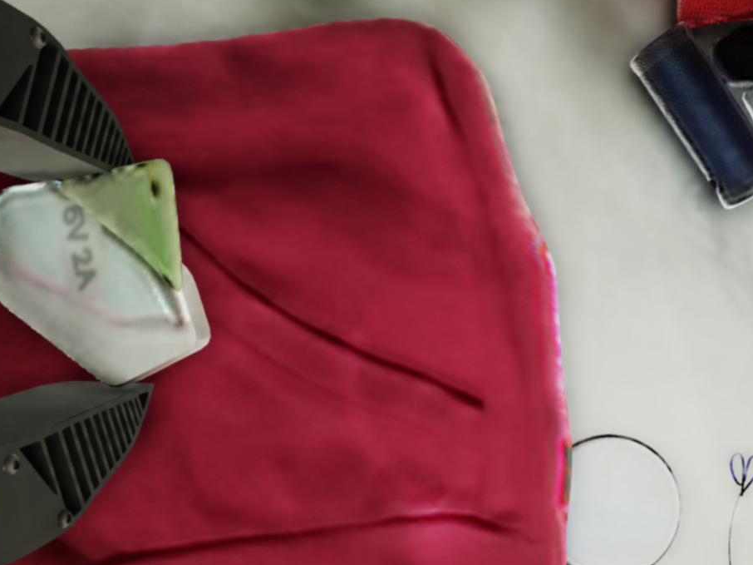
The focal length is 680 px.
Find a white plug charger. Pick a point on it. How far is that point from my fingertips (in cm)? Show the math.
Where the fingertips would meet: at (108, 284), depth: about 18.3 cm
White plug charger: at (86, 261), depth: about 16.6 cm
Ahead = object depth - fingertip depth = 16.6 - 18.3 = -1.7 cm
Right of the fingertips: about 0.3 cm
Down from the fingertips: about -0.4 cm
Total distance = sqrt(ahead^2 + right^2 + down^2) = sqrt((-1.7)^2 + 0.3^2 + (-0.4)^2) = 1.8 cm
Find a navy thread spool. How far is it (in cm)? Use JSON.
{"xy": [696, 105], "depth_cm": 22.0}
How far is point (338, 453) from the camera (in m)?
0.20
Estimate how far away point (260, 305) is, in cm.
20.3
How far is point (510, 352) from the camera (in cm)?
20.3
